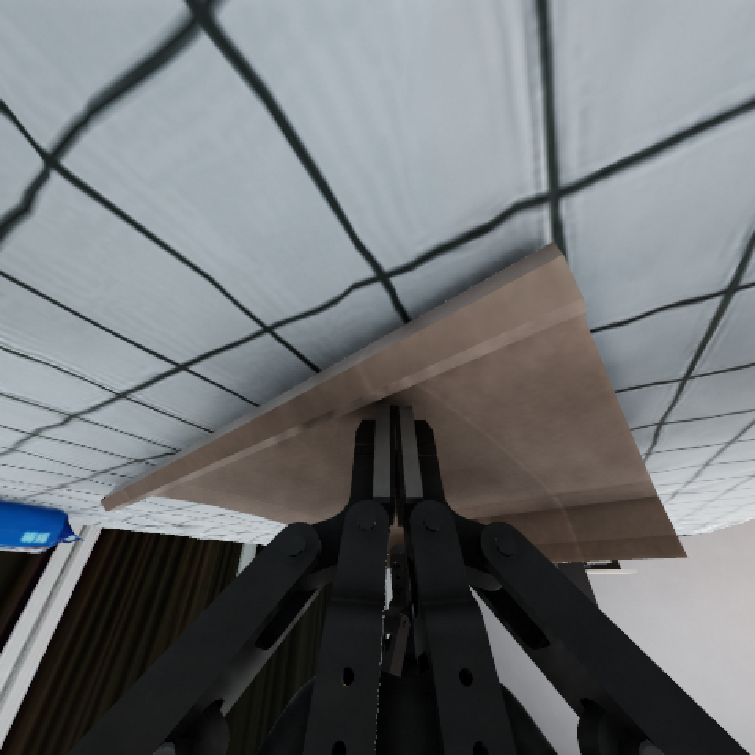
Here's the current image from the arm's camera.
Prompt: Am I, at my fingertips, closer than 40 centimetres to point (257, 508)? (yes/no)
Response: yes

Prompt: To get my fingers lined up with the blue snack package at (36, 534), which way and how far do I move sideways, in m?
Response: 0.301 metres to the left

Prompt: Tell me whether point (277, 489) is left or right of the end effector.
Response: left

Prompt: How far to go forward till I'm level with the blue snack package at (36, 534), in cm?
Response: 2.5 centimetres

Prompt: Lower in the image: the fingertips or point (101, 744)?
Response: point (101, 744)

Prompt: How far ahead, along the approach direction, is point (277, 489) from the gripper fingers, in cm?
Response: 3.3 centimetres

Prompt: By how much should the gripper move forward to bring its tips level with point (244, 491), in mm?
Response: 35 millimetres

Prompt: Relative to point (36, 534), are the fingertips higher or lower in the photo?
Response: higher

